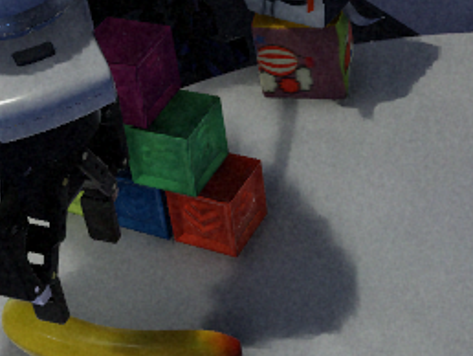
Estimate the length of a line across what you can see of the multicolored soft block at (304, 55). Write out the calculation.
Real size ≈ 8.4 cm
Edge pixels: (256, 56), (353, 54)
Apparent size = √((353 − 256)² + (56 − 54)²) = 97 px
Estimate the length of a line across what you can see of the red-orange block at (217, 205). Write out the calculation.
Real size ≈ 7.7 cm
Edge pixels: (168, 212), (265, 200)
Apparent size = √((265 − 168)² + (212 − 200)²) = 98 px
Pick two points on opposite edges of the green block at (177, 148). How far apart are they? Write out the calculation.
Real size ≈ 7.1 cm
Edge pixels: (171, 99), (183, 194)
Apparent size = √((183 − 171)² + (194 − 99)²) = 96 px
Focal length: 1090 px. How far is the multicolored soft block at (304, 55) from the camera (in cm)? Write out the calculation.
Depth = focal length × real size ÷ apparent size = 1090 × 8.4 ÷ 97 = 94.4 cm
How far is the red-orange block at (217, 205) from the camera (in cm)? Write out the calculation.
Depth = focal length × real size ÷ apparent size = 1090 × 7.7 ÷ 98 = 85.6 cm
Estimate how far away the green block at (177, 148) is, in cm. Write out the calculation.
Depth = focal length × real size ÷ apparent size = 1090 × 7.1 ÷ 96 = 80.6 cm
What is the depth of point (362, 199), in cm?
84.8
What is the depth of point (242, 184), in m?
0.80
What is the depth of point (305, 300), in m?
0.77
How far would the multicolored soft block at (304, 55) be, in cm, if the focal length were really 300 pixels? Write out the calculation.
Depth = focal length × real size ÷ apparent size = 300 × 8.4 ÷ 97 = 26.0 cm
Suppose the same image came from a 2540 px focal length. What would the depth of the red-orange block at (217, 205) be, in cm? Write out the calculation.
Depth = focal length × real size ÷ apparent size = 2540 × 7.7 ÷ 98 = 199.6 cm
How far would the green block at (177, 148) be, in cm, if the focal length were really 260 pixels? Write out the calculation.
Depth = focal length × real size ÷ apparent size = 260 × 7.1 ÷ 96 = 19.2 cm
